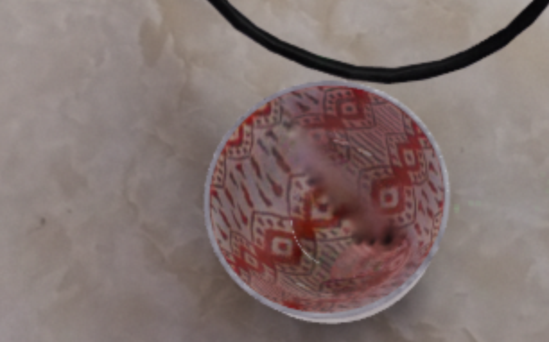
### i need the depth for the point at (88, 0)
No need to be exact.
That's 99 cm.

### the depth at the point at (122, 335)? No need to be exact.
It's about 93 cm away.

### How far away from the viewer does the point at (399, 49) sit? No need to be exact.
96 cm or so.

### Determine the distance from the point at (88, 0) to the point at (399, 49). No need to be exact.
That's roughly 18 cm.

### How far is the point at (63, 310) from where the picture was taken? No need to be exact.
The camera is 94 cm from the point at (63, 310).

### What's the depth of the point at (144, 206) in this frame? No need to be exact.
About 95 cm from the camera.

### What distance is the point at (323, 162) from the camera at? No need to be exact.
Roughly 92 cm.

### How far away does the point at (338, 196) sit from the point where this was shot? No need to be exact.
The camera is 92 cm from the point at (338, 196).

